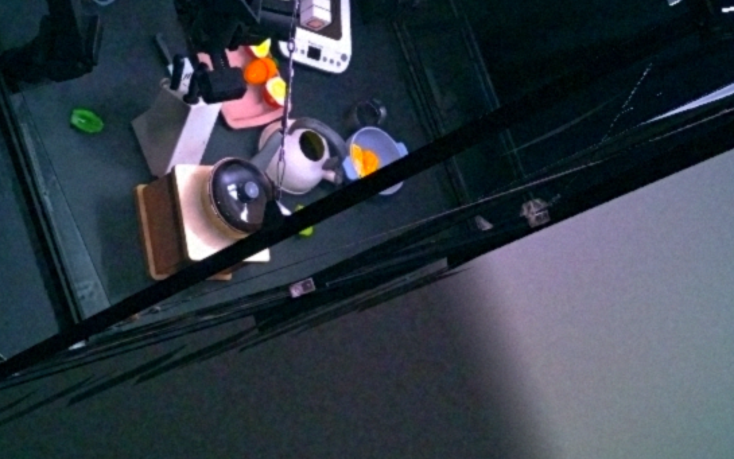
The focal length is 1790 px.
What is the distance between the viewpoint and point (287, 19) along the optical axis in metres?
2.431

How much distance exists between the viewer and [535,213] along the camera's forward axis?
3.265m

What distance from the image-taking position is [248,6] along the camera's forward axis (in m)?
2.374

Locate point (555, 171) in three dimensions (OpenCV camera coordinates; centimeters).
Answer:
(25.8, -7.9, 245.2)

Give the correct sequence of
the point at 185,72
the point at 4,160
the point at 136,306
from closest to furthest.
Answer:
the point at 136,306, the point at 4,160, the point at 185,72

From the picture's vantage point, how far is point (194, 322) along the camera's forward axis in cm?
268.6

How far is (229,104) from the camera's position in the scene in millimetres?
2886

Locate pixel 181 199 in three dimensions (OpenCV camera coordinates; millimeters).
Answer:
(-272, -43, 2624)

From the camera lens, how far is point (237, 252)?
2034 mm

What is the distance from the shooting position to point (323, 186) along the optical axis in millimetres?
2970

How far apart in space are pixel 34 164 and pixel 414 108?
2.657 ft

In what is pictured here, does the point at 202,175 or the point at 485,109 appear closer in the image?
the point at 202,175

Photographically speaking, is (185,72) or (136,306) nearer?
(136,306)

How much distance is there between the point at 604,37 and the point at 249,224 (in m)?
0.834

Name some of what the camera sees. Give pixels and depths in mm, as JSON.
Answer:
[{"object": "dark grey cylinder", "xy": [350, 117], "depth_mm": 3031}, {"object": "green leaf", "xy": [77, 116], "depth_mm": 2677}, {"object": "toy saucepan", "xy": [210, 214], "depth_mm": 2618}]

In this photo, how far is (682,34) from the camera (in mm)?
1568

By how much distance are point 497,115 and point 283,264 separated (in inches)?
46.21

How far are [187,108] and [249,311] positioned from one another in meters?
0.348
